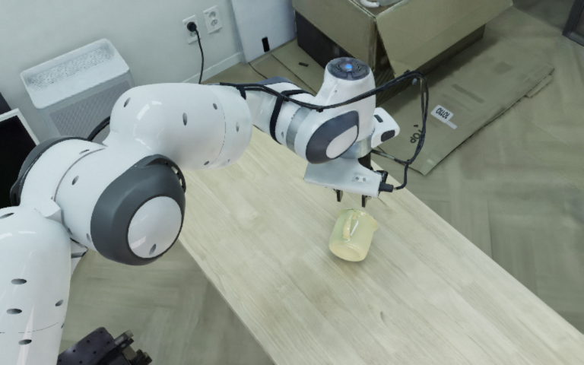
Next, the distance between the flattened carton located at 464,103 and the yellow cup located at 347,233. [m] Answer in a sentence. Answer: They're about 1.52 m apart.
which is nearer, the flattened carton located at 464,103 or pixel 36,106
Answer in a sentence. Answer: The closer one is pixel 36,106.
depth from camera for the yellow cup located at 347,233
[m] Tell me briefly. Answer: 1.19 m from the camera.
how far away is pixel 495,95 from the camera in this shot
[m] Answer in a sentence. Answer: The camera is 2.51 m from pixel 495,95.
How far off is pixel 460,260 from whoever took this picture, in m? Answer in a sentence. Answer: It's about 1.25 m away.
Compute the depth of pixel 433,268 in camera coordinates. [m] Tell me briefly. Answer: Maybe 1.24 m.
